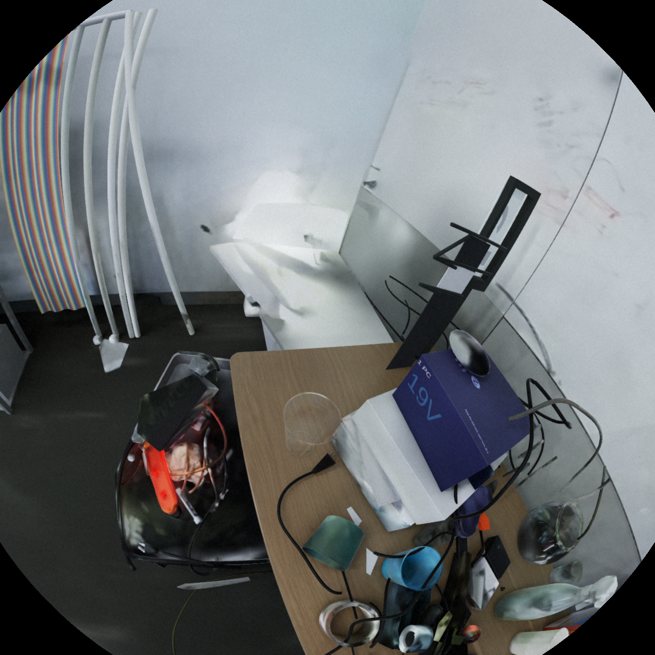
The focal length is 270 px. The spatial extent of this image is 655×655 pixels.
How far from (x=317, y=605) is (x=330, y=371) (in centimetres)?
51.0

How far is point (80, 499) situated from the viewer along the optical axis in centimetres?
57.3

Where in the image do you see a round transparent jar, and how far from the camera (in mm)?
(554, 532), 295 mm

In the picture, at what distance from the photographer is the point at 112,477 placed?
0.70m

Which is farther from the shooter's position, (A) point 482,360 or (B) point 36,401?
(B) point 36,401

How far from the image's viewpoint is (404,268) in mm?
1023

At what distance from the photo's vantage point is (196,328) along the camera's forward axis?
1.38m

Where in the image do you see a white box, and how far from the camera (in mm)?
[378,493], 370 mm

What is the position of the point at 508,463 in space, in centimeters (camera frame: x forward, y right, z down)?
(57.6, 51.2, 38.4)

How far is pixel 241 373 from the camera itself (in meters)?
0.57

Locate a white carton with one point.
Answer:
(417,476)

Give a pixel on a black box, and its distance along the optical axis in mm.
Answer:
[495,551], 339 mm

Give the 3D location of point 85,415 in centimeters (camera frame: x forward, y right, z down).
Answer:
(82.0, -108.8, 39.4)

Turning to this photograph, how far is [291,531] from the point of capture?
0.36 metres

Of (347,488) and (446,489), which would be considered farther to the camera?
(347,488)

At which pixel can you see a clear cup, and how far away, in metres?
(310,422), 0.493 metres

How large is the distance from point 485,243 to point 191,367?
0.70 meters

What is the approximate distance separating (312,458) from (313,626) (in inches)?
12.82

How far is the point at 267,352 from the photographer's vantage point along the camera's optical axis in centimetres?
63.7

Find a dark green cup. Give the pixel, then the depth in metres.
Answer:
[338, 550], 0.295 metres

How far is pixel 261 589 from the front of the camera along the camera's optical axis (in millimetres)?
598

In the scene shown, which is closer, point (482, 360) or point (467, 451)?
point (467, 451)

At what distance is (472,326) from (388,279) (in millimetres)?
477
